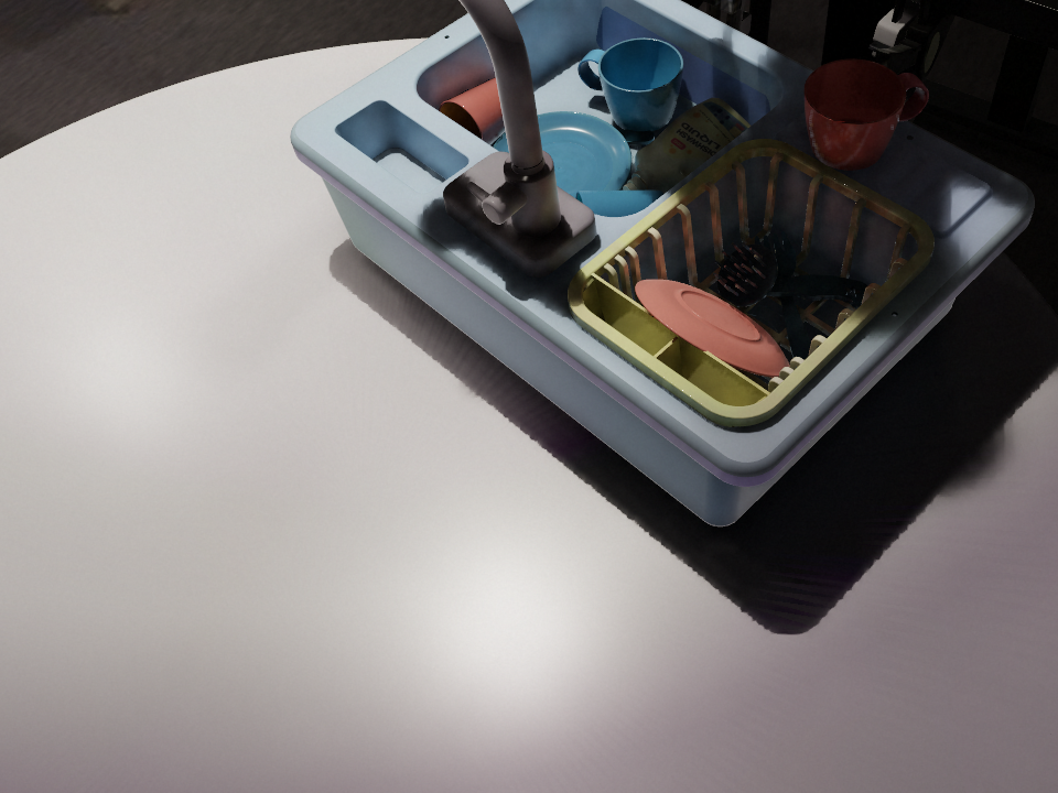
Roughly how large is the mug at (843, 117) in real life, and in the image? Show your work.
True size ≈ 6.4 cm
Edge pixels: (813, 152), (888, 67)
Size in pixels = √((888 - 813)² + (152 - 67)²) = 113 px
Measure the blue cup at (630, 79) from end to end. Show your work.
True size ≈ 6.3 cm
Edge pixels: (630, 39), (630, 129)
Size in pixels = 129 - 39 = 90 px
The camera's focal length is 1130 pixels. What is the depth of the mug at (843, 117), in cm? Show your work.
Depth = focal length × true size / size in pixels = 1130 × 6.4 / 113 = 64.0 cm
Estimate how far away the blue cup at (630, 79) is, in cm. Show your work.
Depth = focal length × true size / size in pixels = 1130 × 6.3 / 90 = 79.1 cm
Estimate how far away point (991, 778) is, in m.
0.557
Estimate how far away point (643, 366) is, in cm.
58.6
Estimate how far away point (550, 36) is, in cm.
81.7
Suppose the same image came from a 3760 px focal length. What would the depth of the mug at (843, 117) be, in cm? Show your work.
Depth = focal length × true size / size in pixels = 3760 × 6.4 / 113 = 213.0 cm
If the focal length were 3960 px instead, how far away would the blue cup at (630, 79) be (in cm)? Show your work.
Depth = focal length × true size / size in pixels = 3960 × 6.3 / 90 = 277.2 cm
